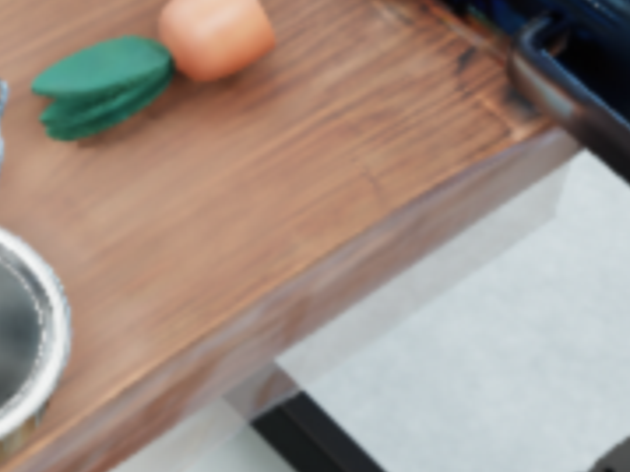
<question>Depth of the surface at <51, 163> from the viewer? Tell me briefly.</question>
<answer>82 cm.</answer>
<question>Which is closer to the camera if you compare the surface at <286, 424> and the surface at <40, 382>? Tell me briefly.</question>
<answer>The surface at <40, 382> is the nearer one.</answer>
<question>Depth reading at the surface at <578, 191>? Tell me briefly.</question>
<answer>Its depth is about 175 cm.</answer>
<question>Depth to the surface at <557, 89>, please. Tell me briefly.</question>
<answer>That's 82 cm.</answer>
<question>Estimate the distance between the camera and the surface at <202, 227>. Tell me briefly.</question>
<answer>Somewhere near 81 cm.</answer>
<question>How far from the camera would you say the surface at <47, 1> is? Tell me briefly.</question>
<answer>87 cm.</answer>
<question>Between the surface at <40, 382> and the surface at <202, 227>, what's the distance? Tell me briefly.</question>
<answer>Close to 11 cm.</answer>
